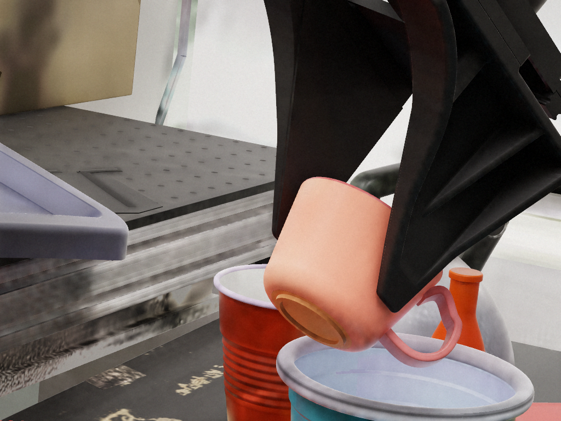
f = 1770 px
1. Estimate the distance between the camera and the small cup at (x=341, y=251). [feet]
2.0 feet
2. Distance of the spot at (x=26, y=33) from the lens, in feet?
4.6 feet
3. Is the spot at (x=244, y=220) at less than 2 feet from the camera? True or false?
False
4. How far does the spot at (x=301, y=263) lie from the point of view of this shot, in feet?
2.0 feet
